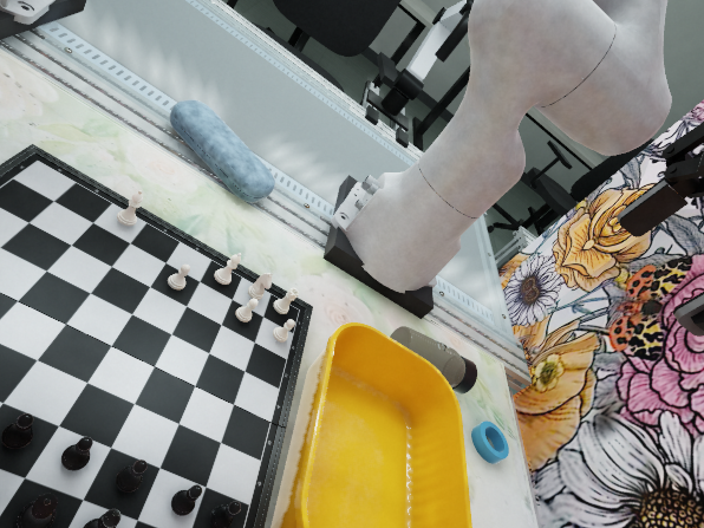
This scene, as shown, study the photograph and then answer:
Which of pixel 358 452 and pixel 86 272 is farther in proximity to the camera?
pixel 358 452

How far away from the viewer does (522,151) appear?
0.57 meters

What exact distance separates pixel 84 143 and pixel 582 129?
0.54 m

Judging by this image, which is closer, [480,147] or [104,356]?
[104,356]

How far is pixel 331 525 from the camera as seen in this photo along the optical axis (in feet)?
1.33

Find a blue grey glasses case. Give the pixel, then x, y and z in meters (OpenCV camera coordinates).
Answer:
(241, 171), at (-0.137, -0.114, 0.603)

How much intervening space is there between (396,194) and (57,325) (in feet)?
1.33

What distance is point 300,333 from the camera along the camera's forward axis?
19.90 inches

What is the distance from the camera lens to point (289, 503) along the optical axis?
356 millimetres

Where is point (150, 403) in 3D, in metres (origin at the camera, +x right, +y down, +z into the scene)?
(-0.150, 0.104, 0.365)

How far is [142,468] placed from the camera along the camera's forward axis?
0.31 meters

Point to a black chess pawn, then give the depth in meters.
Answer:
(19, 437), 0.294 meters

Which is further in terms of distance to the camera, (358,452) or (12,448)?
(358,452)

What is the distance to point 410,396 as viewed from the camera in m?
0.54

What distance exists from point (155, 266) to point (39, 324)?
0.11 metres

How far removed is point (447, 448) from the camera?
482 mm

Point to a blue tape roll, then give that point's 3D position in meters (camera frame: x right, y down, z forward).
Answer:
[501, 452], at (0.179, 0.227, 0.585)

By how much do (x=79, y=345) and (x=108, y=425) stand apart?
0.07 m

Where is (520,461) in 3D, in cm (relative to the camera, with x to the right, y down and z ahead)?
(21.6, 25.3, 62.5)

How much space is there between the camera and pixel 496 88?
0.51m
